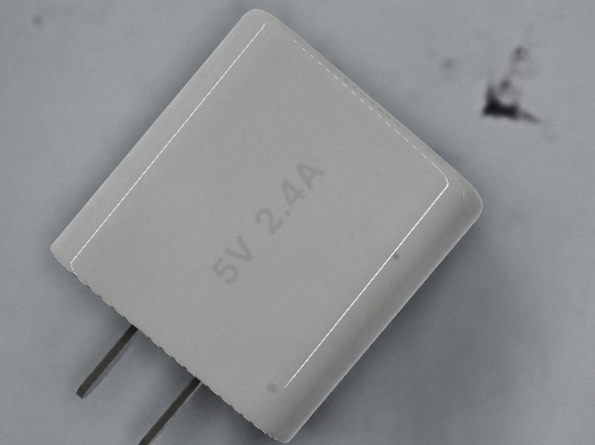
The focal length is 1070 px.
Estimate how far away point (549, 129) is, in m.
0.189
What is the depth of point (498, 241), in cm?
18.9
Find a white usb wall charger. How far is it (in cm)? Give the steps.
Location: (233, 265)
Edge pixels: (122, 160), (358, 359)
Size in pixels = √((358 - 122)² + (359 - 160)²) = 309 px
True size ≈ 4.7 cm
Depth = focal length × true size / size in pixels = 1070 × 4.7 / 309 = 16.3 cm
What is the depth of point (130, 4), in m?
0.188
